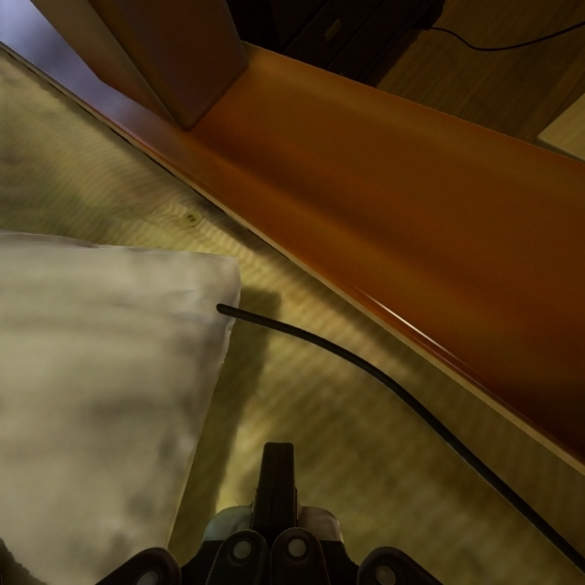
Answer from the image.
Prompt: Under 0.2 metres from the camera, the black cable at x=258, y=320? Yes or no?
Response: Yes

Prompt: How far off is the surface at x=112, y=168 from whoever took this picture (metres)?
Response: It's 0.282 metres away.

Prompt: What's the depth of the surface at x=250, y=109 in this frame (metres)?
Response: Depth: 0.105 metres.

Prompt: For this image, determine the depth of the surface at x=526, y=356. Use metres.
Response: 0.061 metres, roughly.

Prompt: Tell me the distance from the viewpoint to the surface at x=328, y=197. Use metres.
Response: That's 0.085 metres.

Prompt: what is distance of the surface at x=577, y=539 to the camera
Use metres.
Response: 0.120 metres or so.

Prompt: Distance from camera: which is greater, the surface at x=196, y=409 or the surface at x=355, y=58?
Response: Probably the surface at x=355, y=58.

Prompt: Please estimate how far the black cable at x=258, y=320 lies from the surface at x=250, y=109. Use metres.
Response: Estimated: 0.083 metres.

